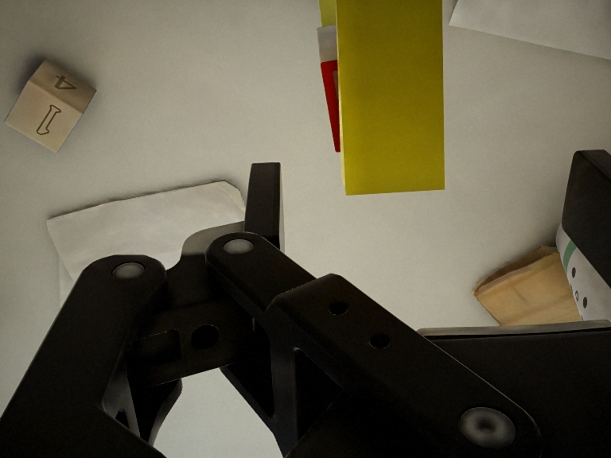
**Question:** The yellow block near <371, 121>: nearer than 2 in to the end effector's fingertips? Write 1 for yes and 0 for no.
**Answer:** 1

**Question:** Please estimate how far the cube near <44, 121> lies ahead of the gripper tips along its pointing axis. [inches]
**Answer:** 6.7 in

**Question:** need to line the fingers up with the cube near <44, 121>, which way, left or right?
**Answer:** Left

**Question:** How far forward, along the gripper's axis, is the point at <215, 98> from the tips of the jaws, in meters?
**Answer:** 0.200 m

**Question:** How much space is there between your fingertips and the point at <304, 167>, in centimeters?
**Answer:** 22.2 cm

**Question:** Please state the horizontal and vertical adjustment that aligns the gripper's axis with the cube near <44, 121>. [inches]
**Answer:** 6.1 in left, then 1.6 in down

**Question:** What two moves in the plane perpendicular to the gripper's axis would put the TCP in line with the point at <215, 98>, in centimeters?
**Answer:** 7.1 cm left, then 3.9 cm down

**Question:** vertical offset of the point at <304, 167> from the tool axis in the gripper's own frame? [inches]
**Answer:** 3.3 in down

